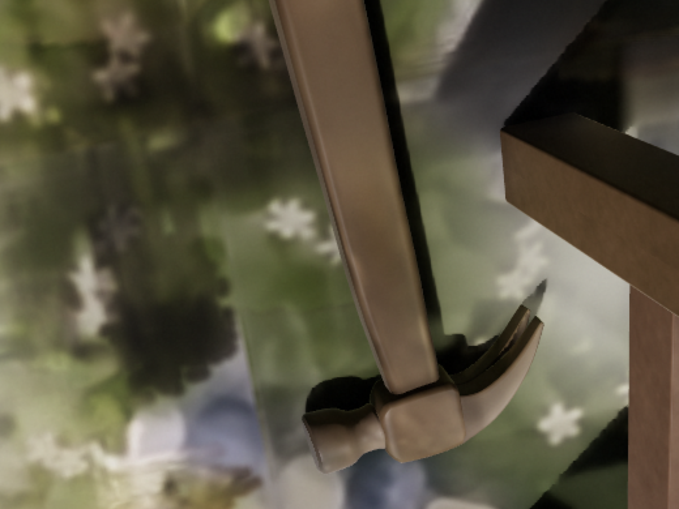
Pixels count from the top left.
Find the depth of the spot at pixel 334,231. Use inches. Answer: 18.2 inches
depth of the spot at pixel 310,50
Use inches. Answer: 16.6 inches
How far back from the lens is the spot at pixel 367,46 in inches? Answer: 16.8 inches
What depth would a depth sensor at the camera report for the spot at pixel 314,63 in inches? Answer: 16.6 inches
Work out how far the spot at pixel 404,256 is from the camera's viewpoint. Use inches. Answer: 18.2 inches
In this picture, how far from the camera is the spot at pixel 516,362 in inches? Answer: 19.3 inches
